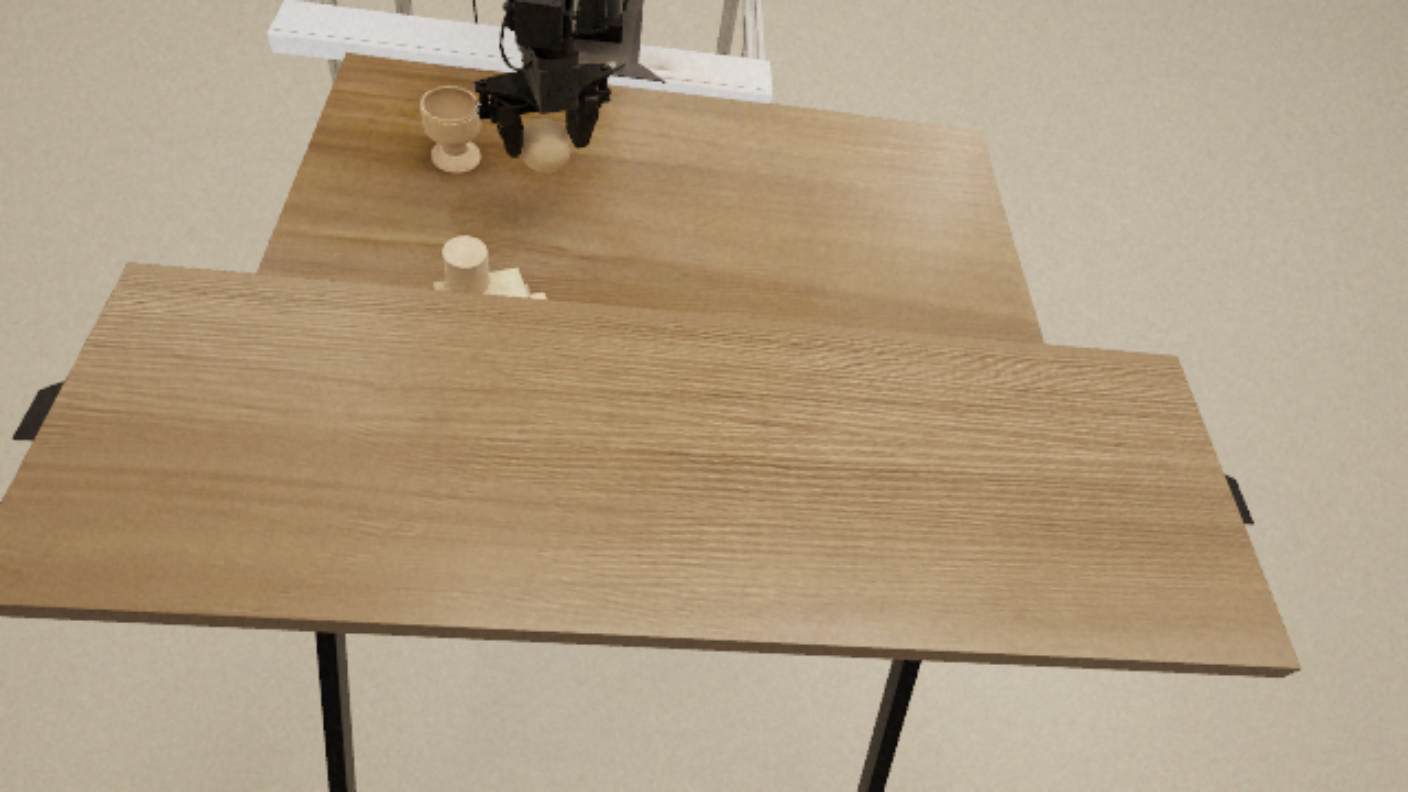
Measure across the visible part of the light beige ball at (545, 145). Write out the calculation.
True size ≈ 4.0 cm
Edge pixels: (542, 171), (550, 119)
Size in pixels = √((550 − 542)² + (171 − 119)²) = 53 px
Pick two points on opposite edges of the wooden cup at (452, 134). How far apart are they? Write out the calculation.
True size ≈ 7.1 cm
Edge pixels: (446, 86), (457, 173)
Size in pixels = √((457 − 446)² + (173 − 86)²) = 88 px
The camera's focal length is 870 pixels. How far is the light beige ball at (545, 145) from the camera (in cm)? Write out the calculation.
Depth = focal length × true size ÷ size in pixels = 870 × 4.0 ÷ 53 = 65.7 cm
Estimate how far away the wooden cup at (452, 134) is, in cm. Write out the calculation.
Depth = focal length × true size ÷ size in pixels = 870 × 7.1 ÷ 88 = 70.2 cm
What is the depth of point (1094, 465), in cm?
49.6
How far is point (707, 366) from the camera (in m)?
0.499
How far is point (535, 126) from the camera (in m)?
0.668
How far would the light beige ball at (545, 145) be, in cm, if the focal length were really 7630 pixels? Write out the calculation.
Depth = focal length × true size ÷ size in pixels = 7630 × 4.0 ÷ 53 = 575.8 cm
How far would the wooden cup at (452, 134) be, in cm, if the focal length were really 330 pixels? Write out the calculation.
Depth = focal length × true size ÷ size in pixels = 330 × 7.1 ÷ 88 = 26.6 cm
